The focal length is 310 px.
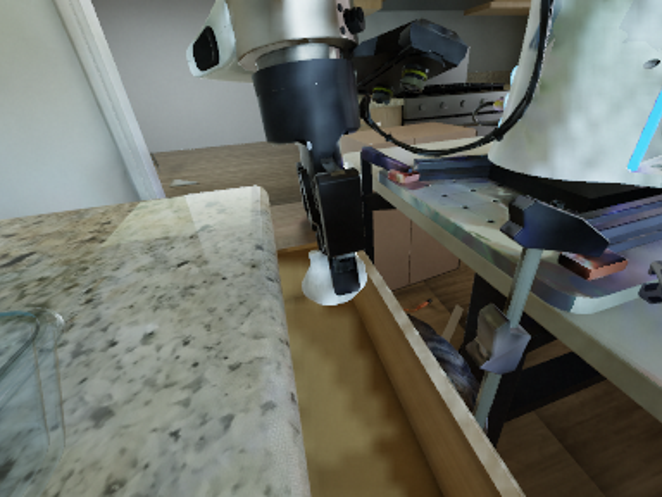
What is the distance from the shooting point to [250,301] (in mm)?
235

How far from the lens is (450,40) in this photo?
0.187 meters

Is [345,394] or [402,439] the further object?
[345,394]

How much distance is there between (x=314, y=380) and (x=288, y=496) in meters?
0.247

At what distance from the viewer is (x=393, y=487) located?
261 millimetres

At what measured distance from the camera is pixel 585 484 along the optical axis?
81.3 cm

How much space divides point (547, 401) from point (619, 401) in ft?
2.723

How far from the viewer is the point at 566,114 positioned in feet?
0.757

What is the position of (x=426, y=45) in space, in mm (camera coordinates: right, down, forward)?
(60, -125, 184)

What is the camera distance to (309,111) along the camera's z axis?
0.204 meters

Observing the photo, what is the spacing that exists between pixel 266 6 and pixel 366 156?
0.836 ft

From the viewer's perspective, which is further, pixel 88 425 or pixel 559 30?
pixel 559 30

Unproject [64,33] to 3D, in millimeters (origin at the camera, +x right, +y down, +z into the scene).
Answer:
(-1038, -849, 1316)

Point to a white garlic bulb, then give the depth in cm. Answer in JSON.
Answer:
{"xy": [314, 290], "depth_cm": 26.2}

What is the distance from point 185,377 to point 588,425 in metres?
1.318

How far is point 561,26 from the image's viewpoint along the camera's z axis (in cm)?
21.7

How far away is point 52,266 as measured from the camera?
1.032ft

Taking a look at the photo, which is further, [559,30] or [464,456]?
[559,30]
